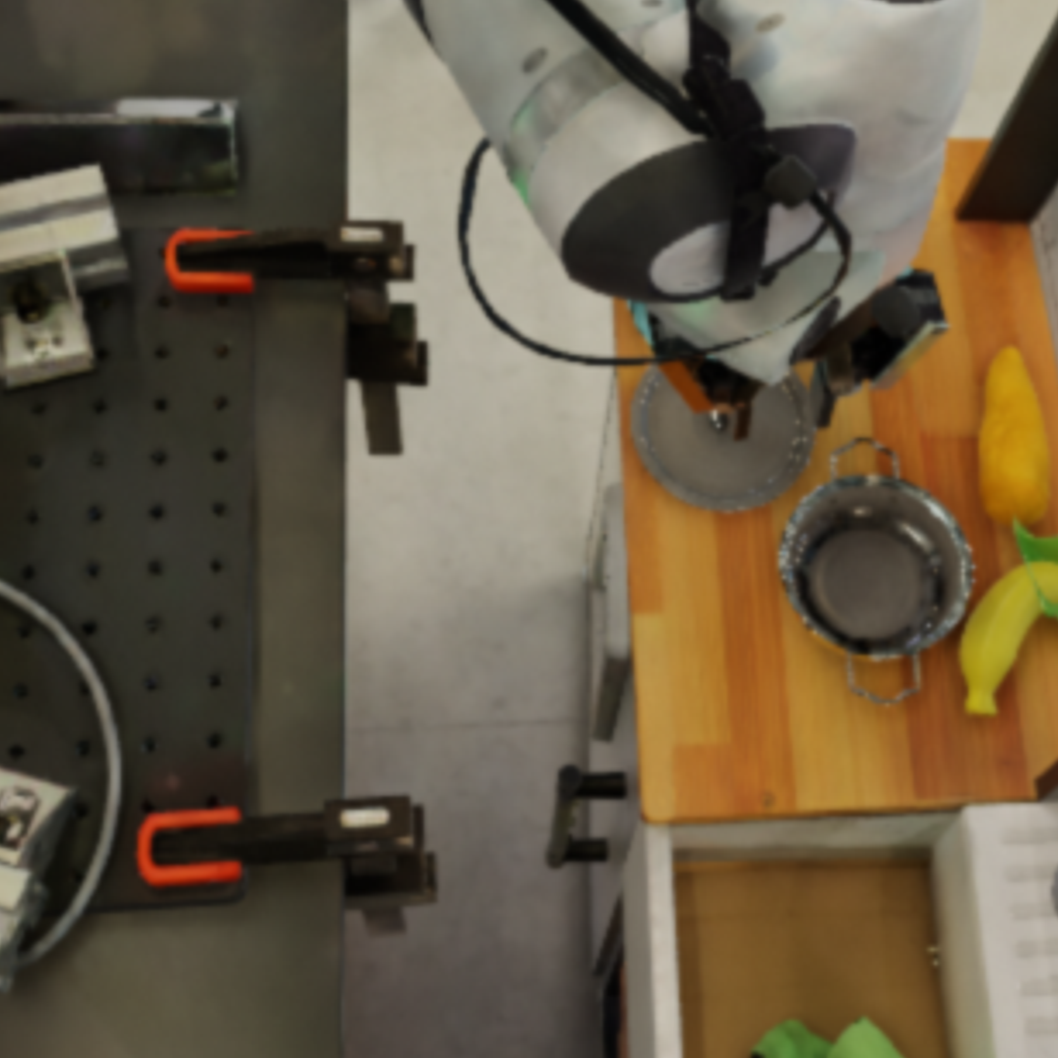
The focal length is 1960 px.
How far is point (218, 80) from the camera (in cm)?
94.5
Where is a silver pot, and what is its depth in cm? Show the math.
Pixel: (908, 584)
Edge pixels: (789, 522), (957, 621)
Span in pixels = √((957 − 789)² + (621 − 522)²) = 195 px
Physical span ≈ 9.9 cm
Depth = focal length × physical span / span in pixels = 1960 × 9.9 / 195 = 99.5 cm
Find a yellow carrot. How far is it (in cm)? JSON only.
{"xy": [1025, 484], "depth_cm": 101.8}
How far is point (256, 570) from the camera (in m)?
0.842
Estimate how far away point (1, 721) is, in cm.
78.7
